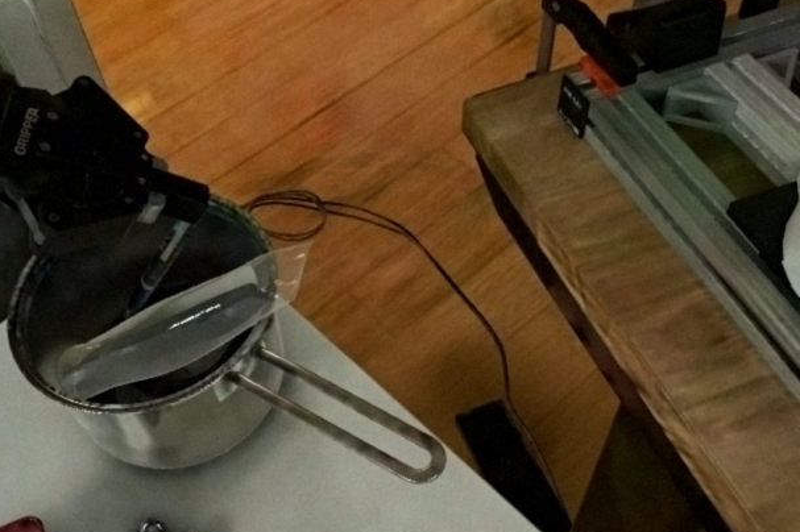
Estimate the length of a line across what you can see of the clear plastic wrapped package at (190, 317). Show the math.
Actual span ≈ 4.1 cm
Edge pixels: (178, 293), (208, 352)
Span in pixels = √((208 - 178)² + (352 - 293)²) = 66 px
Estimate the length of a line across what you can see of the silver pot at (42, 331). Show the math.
Actual span ≈ 12.7 cm
Edge pixels: (150, 467), (277, 317)
Span in pixels = √((277 - 150)² + (467 - 317)²) = 197 px
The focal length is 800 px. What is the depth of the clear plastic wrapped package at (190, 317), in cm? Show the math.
Distance from the camera = focal length × actual span / span in pixels = 800 × 4.1 / 66 = 49.7 cm
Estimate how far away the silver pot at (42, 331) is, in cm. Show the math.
Distance from the camera = focal length × actual span / span in pixels = 800 × 12.7 / 197 = 51.6 cm
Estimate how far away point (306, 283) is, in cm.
149.5
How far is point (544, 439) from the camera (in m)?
1.25
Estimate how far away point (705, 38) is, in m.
0.62
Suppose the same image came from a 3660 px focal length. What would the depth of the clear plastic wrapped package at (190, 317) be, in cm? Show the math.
Distance from the camera = focal length × actual span / span in pixels = 3660 × 4.1 / 66 = 227.4 cm
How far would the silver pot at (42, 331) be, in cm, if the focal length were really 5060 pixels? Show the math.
Distance from the camera = focal length × actual span / span in pixels = 5060 × 12.7 / 197 = 326.2 cm
